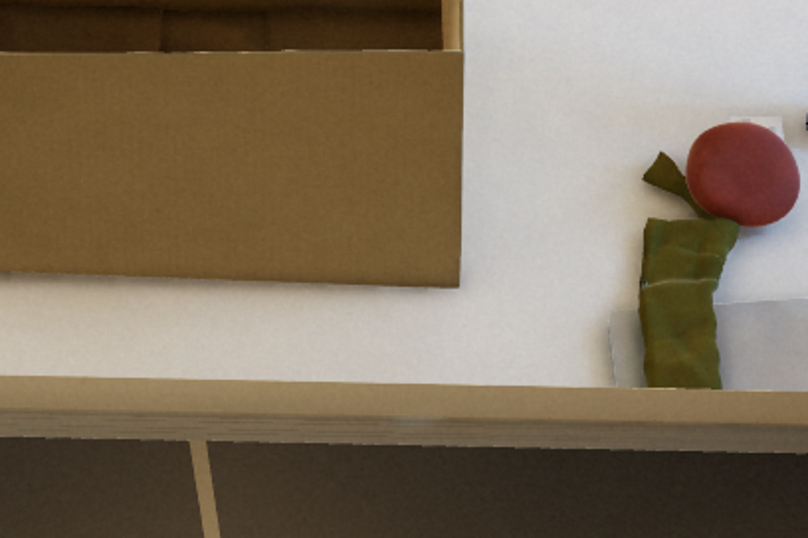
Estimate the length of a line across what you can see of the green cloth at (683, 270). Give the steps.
Physical span ≈ 7.3 cm
Edges: (642, 269), (722, 271)
Span in the image = sqrt((722 - 642)^2 + (271 - 269)^2) = 80 px
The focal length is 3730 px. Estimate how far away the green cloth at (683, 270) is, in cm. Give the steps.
Depth = focal length * physical span / span in the image = 3730 * 7.3 / 80 = 340.4 cm
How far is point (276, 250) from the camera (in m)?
3.417
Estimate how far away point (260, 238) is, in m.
3.409
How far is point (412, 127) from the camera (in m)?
3.329
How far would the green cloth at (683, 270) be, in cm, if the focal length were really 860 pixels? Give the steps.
Depth = focal length * physical span / span in the image = 860 * 7.3 / 80 = 78.5 cm
